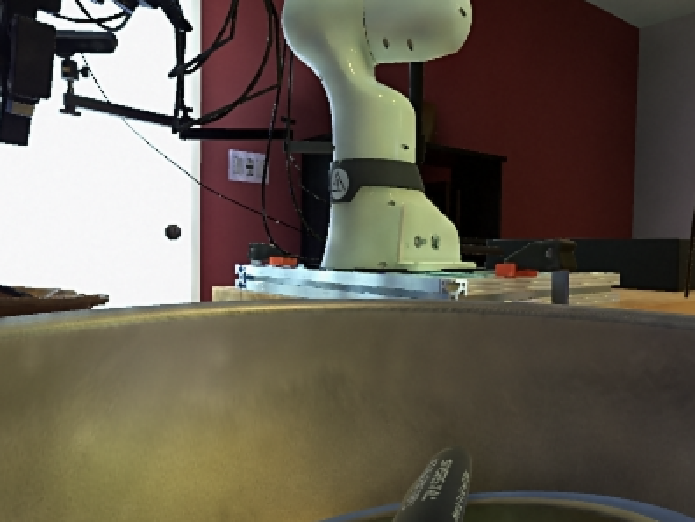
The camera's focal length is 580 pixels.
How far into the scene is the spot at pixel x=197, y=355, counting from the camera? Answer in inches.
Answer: about 6.4 in
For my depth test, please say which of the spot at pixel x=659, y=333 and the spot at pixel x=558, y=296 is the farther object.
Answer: the spot at pixel x=558, y=296
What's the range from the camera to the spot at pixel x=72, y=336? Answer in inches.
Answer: about 5.5 in
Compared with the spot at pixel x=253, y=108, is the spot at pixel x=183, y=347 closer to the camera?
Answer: yes
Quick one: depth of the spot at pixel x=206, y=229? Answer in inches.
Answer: about 94.0 in
